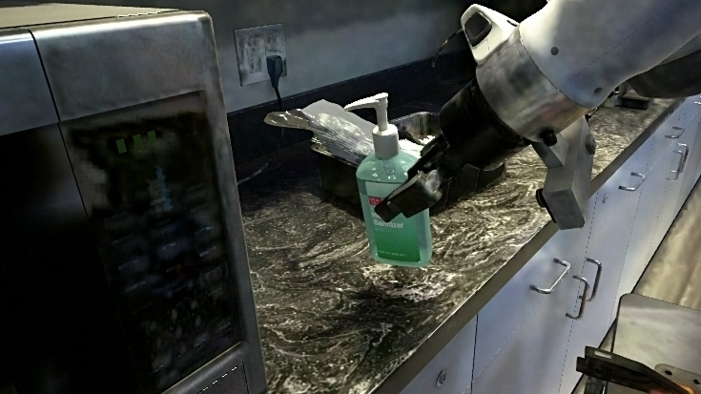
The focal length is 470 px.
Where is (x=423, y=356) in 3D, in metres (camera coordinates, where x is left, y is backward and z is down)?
(-0.079, -0.514, 0.172)

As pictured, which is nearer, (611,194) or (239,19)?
(239,19)

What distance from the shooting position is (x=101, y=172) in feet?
0.88

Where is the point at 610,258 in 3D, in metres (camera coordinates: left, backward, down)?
(-0.697, -1.274, 0.163)

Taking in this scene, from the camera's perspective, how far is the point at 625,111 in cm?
122.0

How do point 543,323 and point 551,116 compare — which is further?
point 543,323

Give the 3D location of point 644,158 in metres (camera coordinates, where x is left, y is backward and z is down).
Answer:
(-0.780, -1.262, -0.101)

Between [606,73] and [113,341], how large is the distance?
1.233ft

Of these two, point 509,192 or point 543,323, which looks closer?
point 509,192

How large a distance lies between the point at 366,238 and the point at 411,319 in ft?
0.61

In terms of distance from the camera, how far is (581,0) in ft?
1.02

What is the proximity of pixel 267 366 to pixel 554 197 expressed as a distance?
31.9cm

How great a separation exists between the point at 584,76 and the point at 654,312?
0.44 m

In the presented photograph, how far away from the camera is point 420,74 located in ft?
4.52

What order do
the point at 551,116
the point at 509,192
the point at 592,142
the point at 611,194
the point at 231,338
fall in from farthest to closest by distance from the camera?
the point at 611,194 → the point at 509,192 → the point at 592,142 → the point at 231,338 → the point at 551,116

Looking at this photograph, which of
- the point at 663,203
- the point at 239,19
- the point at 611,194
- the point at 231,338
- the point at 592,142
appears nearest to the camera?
the point at 231,338

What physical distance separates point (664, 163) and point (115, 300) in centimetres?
171.7

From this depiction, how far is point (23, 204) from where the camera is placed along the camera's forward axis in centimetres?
24.4

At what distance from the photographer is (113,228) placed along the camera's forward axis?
28.4 cm

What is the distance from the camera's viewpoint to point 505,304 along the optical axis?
722 mm

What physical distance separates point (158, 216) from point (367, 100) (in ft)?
0.74

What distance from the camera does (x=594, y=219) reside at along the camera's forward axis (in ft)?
3.34

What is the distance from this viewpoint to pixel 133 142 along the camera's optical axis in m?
0.28
